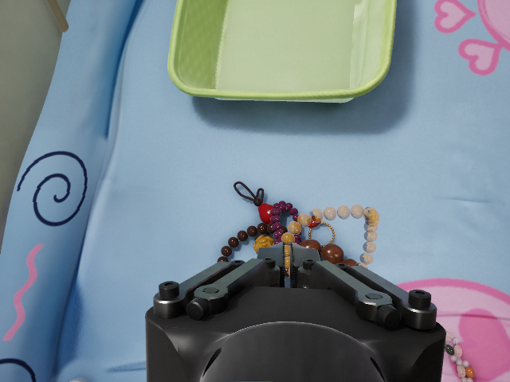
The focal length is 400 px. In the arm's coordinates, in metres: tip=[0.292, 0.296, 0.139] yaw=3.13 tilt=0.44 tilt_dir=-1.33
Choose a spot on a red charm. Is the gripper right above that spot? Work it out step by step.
Red charm: at (257, 202)
Spot straight below the gripper: (297, 258)
Gap right in the image ≈ -0.036 m
Gap up in the image ≈ 0.049 m
Image right, in the arm's axes = (cos(yaw), sin(yaw)) = (cos(3.13), sin(3.13)) = (-1.000, 0.012)
Image up, in the arm's axes = (-sin(yaw), cos(yaw)) = (-0.012, -1.000)
Move = gap right × image right + gap up × image up = -0.036 × (-1.000, 0.012) + 0.049 × (-0.012, -1.000) = (0.035, -0.049) m
Target = tip + move = (0.292, 0.296) + (0.035, -0.049) = (0.327, 0.247) m
Length of the move = √(0.035² + (-0.049)²) = 0.060 m
Lined up (within 0.02 m)? 0.060 ≥ 0.02, so no
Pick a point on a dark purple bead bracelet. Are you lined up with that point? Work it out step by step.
Dark purple bead bracelet: at (280, 208)
Spot straight below the gripper: (297, 258)
Gap right in the image ≈ -0.015 m
Gap up in the image ≈ 0.043 m
Image right, in the arm's axes = (cos(yaw), sin(yaw)) = (cos(3.13), sin(3.13)) = (-1.000, 0.012)
Image up, in the arm's axes = (-sin(yaw), cos(yaw)) = (-0.012, -1.000)
Move = gap right × image right + gap up × image up = -0.015 × (-1.000, 0.012) + 0.043 × (-0.012, -1.000) = (0.014, -0.043) m
Target = tip + move = (0.292, 0.296) + (0.014, -0.043) = (0.306, 0.253) m
Length of the move = √(0.014² + (-0.043)²) = 0.045 m
Lined up (within 0.02 m)? 0.045 ≥ 0.02, so no
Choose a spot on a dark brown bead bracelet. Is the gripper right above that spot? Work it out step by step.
Dark brown bead bracelet: at (232, 242)
Spot straight below the gripper: (297, 258)
Gap right in the image ≈ -0.056 m
Gap up in the image ≈ 0.014 m
Image right, in the arm's axes = (cos(yaw), sin(yaw)) = (cos(3.13), sin(3.13)) = (-1.000, 0.012)
Image up, in the arm's axes = (-sin(yaw), cos(yaw)) = (-0.012, -1.000)
Move = gap right × image right + gap up × image up = -0.056 × (-1.000, 0.012) + 0.014 × (-0.012, -1.000) = (0.056, -0.015) m
Target = tip + move = (0.292, 0.296) + (0.056, -0.015) = (0.348, 0.281) m
Length of the move = √(0.056² + (-0.015)²) = 0.058 m
Lined up (within 0.02 m)? 0.058 ≥ 0.02, so no
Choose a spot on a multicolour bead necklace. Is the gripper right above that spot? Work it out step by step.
Multicolour bead necklace: at (471, 372)
Spot straight below the gripper: (297, 258)
Gap right in the image ≈ 0.124 m
Gap up in the image ≈ -0.079 m
Image right, in the arm's axes = (cos(yaw), sin(yaw)) = (cos(3.13), sin(3.13)) = (-1.000, 0.012)
Image up, in the arm's axes = (-sin(yaw), cos(yaw)) = (-0.012, -1.000)
Move = gap right × image right + gap up × image up = 0.124 × (-1.000, 0.012) + (-0.079) × (-0.012, -1.000) = (-0.123, 0.080) m
Target = tip + move = (0.292, 0.296) + (-0.123, 0.080) = (0.169, 0.376) m
Length of the move = √((-0.123)² + 0.080²) = 0.147 m
Lined up (within 0.02 m)? 0.147 ≥ 0.02, so no
